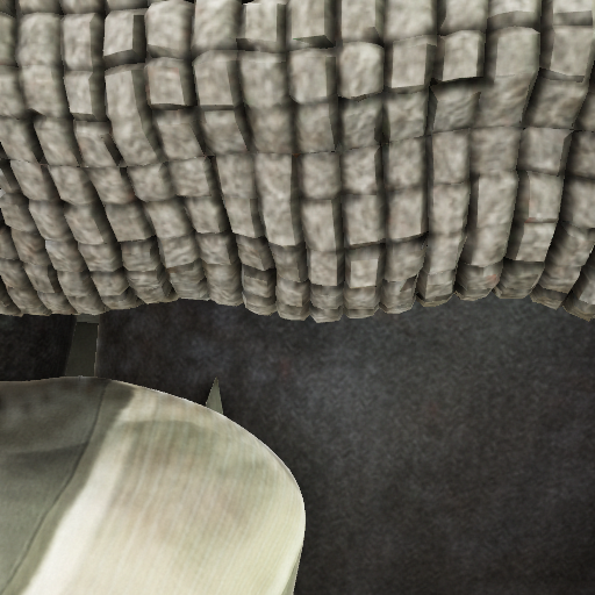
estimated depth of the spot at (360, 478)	354 millimeters
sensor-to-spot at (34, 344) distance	406 millimeters
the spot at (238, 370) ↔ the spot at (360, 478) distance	81 millimeters
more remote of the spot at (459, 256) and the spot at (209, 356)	the spot at (209, 356)
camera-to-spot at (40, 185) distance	169 millimeters
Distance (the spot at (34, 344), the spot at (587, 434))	298 millimeters
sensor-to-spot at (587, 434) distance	345 millimeters
